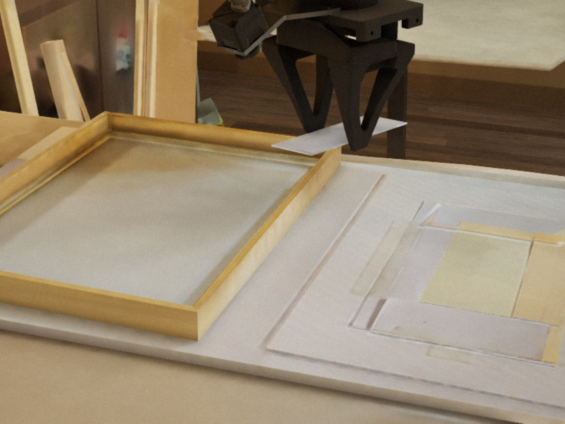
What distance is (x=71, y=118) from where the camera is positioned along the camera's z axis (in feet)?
7.083

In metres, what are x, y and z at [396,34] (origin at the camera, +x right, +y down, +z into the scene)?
(0.078, -0.121, 0.741)

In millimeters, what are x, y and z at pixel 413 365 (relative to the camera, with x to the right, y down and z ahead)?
(71, 83, 585)

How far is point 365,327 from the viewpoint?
620 mm

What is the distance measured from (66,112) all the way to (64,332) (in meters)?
1.593

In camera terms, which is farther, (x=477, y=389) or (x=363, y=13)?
(x=363, y=13)

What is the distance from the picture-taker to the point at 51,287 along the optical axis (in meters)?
0.628

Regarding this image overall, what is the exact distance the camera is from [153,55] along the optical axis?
211.5cm

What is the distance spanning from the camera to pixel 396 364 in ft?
1.924

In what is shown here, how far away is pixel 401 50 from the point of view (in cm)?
72.4

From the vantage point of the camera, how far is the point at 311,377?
57.9cm

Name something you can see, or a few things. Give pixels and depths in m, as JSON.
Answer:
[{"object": "small mat", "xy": [386, 305], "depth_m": 0.643}, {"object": "small white card", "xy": [326, 137], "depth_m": 0.766}]

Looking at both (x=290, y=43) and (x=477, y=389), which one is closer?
(x=477, y=389)

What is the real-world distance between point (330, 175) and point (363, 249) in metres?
0.130

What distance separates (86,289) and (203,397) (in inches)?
4.03

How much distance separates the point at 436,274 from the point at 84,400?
9.38 inches

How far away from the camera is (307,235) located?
738 millimetres
